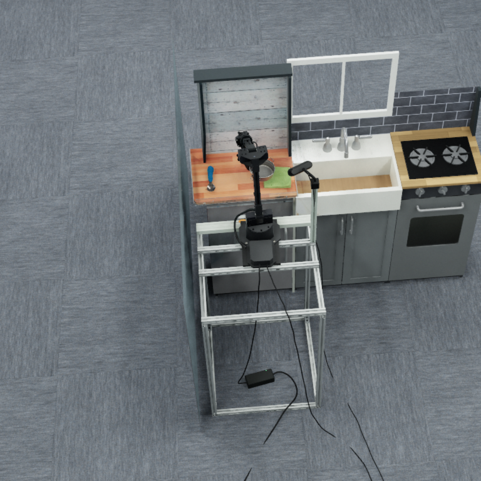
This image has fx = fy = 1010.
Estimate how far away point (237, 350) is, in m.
4.292
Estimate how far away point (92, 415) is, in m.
4.122
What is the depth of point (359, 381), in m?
4.179
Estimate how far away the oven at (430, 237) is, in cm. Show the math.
True size ≈ 33.6 cm
Opposite edges: (393, 240), (473, 234)
Size in pixels = √((473 - 393)² + (240 - 234)²) = 80 px
Depth = focal length · true size / size in pixels = 1010 · 33.6 / 80 = 424.2 cm
